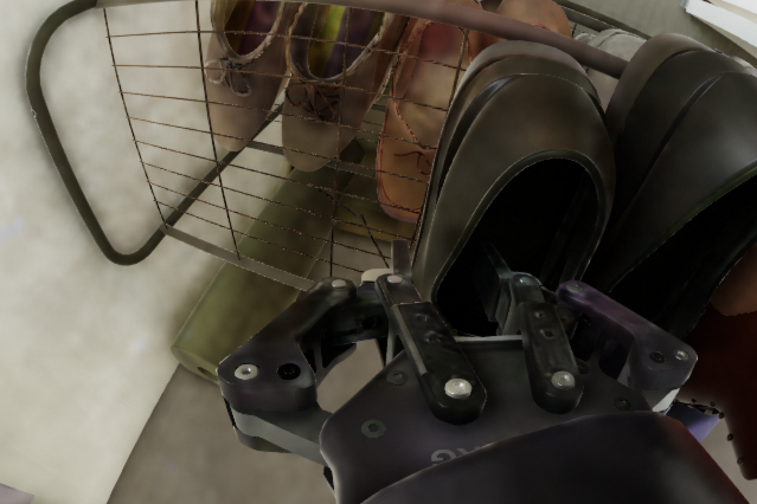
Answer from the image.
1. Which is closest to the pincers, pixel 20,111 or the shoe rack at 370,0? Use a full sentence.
Of pixel 20,111 and the shoe rack at 370,0, the fingers are closer to the shoe rack at 370,0.
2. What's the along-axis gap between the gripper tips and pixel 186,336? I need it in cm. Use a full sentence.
Pixel 186,336 lies ahead of the gripper tips, along the gripper axis, by 21 cm.
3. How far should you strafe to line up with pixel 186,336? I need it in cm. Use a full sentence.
Taken left-right from the claw, pixel 186,336 is located 30 cm to the left.
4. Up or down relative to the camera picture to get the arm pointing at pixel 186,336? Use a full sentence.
In image space, the end effector points at pixel 186,336 after moving down.
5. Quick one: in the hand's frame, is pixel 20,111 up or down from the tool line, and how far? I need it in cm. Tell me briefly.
It's 10 cm up in the gripper's frame.
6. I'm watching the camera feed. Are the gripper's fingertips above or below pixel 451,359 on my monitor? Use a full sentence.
The gripper's fingertips appear above pixel 451,359 in the photo.
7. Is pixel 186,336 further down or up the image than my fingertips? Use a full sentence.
Pixel 186,336 is further down in the image.
